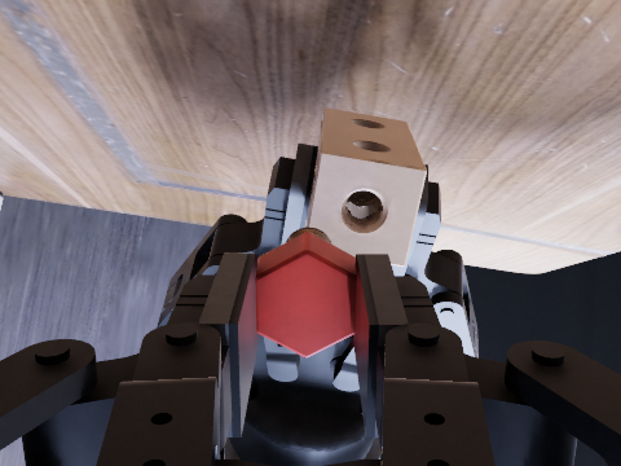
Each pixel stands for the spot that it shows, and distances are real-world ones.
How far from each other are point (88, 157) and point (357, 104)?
0.315 metres

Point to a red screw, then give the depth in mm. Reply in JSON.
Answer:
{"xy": [290, 275], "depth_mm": 156}

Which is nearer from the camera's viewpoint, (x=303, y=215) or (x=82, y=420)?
(x=82, y=420)

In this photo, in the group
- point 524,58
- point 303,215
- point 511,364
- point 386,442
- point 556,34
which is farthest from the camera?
point 524,58

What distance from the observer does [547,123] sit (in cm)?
40.4

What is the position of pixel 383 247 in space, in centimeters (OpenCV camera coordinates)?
(2.1, 0.4, 21.1)

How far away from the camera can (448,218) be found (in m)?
0.681

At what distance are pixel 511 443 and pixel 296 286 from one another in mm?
60

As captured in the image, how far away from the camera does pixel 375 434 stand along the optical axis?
0.431ft

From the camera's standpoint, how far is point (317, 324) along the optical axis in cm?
16.0

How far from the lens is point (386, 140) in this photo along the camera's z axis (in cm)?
22.7

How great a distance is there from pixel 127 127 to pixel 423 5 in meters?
0.297

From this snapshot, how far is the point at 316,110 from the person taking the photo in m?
0.439

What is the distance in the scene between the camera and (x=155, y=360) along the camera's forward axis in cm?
11.1

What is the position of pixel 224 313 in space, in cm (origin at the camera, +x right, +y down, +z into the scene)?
(-1.5, 1.4, 12.8)

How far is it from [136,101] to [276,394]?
23.3cm

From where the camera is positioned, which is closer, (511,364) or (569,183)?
(511,364)

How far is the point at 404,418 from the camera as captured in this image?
0.287 feet
